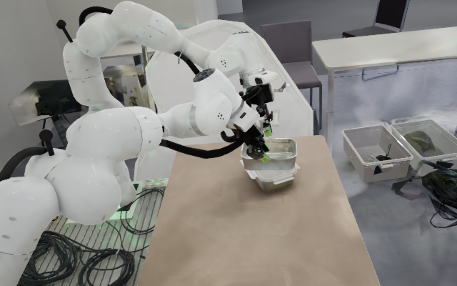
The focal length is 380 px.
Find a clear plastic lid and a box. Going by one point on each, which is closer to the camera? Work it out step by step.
Clear plastic lid: pixel (277, 179), depth ≈ 119.4 cm
Box: pixel (393, 168), depth ≈ 261.3 cm
Comparison: 119.4 < 261.3
Answer: clear plastic lid
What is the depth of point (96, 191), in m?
0.646
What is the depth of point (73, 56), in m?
1.158
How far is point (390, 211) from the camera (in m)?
2.387
